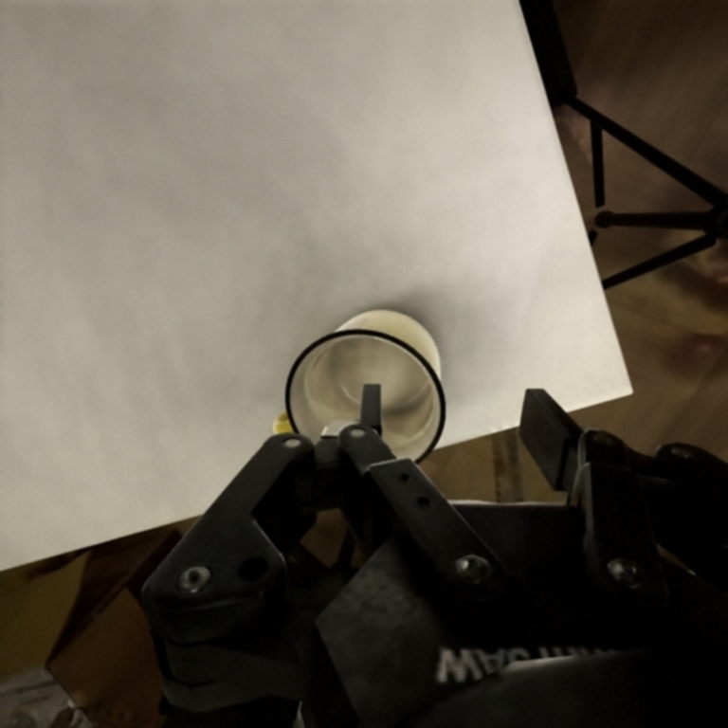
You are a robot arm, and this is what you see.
Question: Find the depth of pixel (276,436). In centimetres, please.
Answer: 12.1 centimeters

Question: Give me the range from the camera to pixel (229,675). In centimetres, please.
Answer: 7.4 centimeters

Question: Order pixel (265,523) and pixel (574,62) by distance to the camera: which is closest?
Answer: pixel (265,523)

Question: Estimate the distance between the camera and pixel (722,272). In centimetres, please.
Answer: 90.4 centimeters

Question: How distant is pixel (574,62) from pixel (529,183)? In centimetres, please.
Answer: 80.1 centimeters

